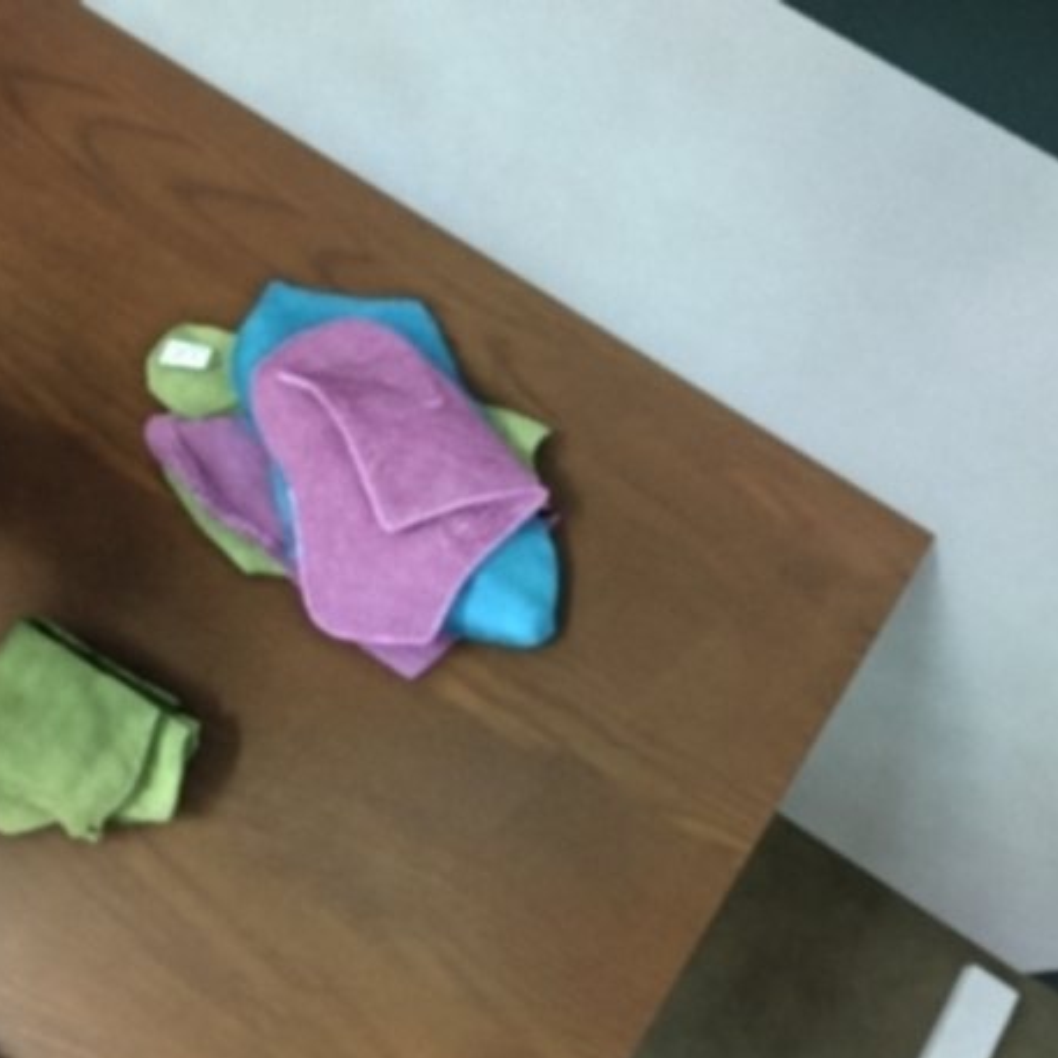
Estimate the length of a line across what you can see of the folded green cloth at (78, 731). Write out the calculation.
Actual size ≈ 13.5 cm
Opposite edges: (16, 832), (118, 667)
Size in pixels = √((118 - 16)² + (832 - 667)²) = 194 px
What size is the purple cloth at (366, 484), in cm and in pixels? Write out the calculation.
Actual size ≈ 22.5 cm
Opposite edges: (256, 366), (461, 585)
Size in pixels = √((461 - 256)² + (585 - 366)²) = 300 px
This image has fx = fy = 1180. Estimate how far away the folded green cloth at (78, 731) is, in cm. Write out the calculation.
Depth = focal length × actual size / size in pixels = 1180 × 13.5 / 194 = 82.1 cm
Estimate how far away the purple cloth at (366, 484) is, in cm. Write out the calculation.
Depth = focal length × actual size / size in pixels = 1180 × 22.5 / 300 = 88.5 cm
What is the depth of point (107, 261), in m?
0.98
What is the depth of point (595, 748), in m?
0.89
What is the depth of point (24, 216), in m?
0.99
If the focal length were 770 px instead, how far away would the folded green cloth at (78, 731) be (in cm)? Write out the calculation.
Depth = focal length × actual size / size in pixels = 770 × 13.5 / 194 = 53.6 cm
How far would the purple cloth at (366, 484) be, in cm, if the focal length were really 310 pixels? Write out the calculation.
Depth = focal length × actual size / size in pixels = 310 × 22.5 / 300 = 23.2 cm
